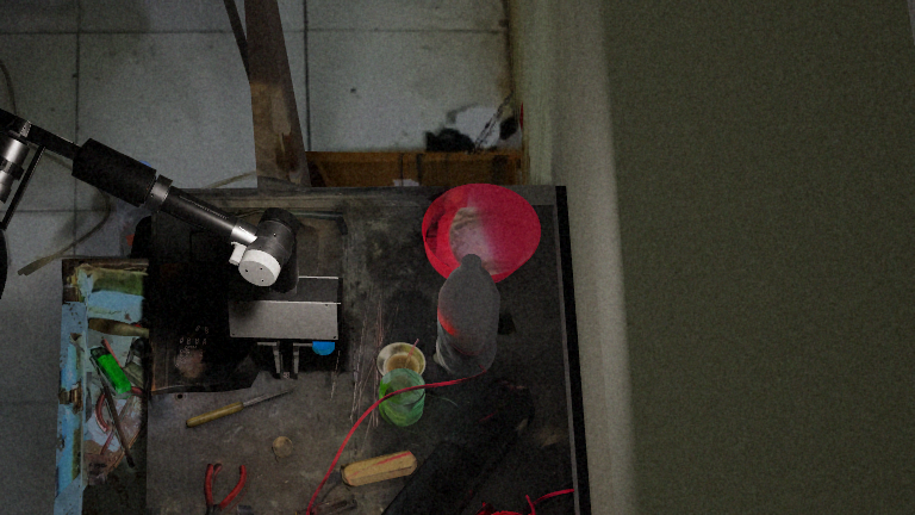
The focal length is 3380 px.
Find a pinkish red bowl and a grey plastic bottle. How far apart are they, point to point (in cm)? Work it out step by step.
Pinkish red bowl: pixel (461, 228), depth ≈ 469.4 cm
Grey plastic bottle: pixel (466, 349), depth ≈ 448.5 cm
Offset across the image ≈ 16.3 cm
Depth offset = 469.4 - 448.5 = 20.9 cm
Distance = √(offset across the image² + depth offset²) = √(16.3² + 20.9²) = 26.5 cm
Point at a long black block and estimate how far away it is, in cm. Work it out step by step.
Location: (506, 401)
Opposite edges: (442, 440), (488, 478)
Size in the image = √((488 - 442)² + (478 - 440)²) = 60 px
Physical size ≈ 8.0 cm
Distance from the camera = focal length · physical size / size in the image = 3380 · 8.0 / 60 = 450.7 cm
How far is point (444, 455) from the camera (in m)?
4.436
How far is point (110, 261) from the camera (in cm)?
467.3
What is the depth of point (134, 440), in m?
4.551
